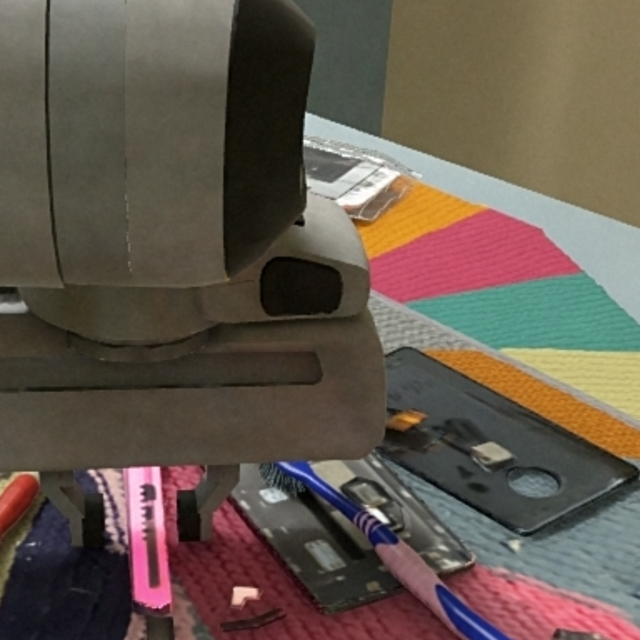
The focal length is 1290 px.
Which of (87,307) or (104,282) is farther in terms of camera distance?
(87,307)

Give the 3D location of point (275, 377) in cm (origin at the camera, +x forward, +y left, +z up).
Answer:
(51.2, 1.8, -2.3)

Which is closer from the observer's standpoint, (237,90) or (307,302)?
(237,90)

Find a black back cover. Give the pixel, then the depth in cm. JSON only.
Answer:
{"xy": [449, 444], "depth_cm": 63.7}

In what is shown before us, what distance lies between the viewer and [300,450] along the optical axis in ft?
1.728

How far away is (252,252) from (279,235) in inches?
0.53

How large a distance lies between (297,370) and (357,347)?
0.028 metres

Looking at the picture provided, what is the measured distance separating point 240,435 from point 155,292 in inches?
3.50

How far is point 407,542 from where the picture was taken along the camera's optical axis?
56.4 centimetres

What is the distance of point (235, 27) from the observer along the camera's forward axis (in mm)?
340

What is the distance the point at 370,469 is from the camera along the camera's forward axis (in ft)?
2.000

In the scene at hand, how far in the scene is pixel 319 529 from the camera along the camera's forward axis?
568 mm

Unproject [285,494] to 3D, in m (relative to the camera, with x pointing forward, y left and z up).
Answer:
(0.589, 0.016, -0.080)

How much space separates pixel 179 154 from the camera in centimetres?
33.4

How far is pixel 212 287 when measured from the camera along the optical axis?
18.18 inches

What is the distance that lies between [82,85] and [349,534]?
0.291 metres

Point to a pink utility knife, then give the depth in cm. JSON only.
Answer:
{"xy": [154, 584], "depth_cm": 52.6}

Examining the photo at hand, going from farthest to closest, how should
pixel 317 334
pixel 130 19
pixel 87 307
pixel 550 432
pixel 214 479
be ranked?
pixel 550 432
pixel 214 479
pixel 317 334
pixel 87 307
pixel 130 19

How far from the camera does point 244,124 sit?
0.338 metres
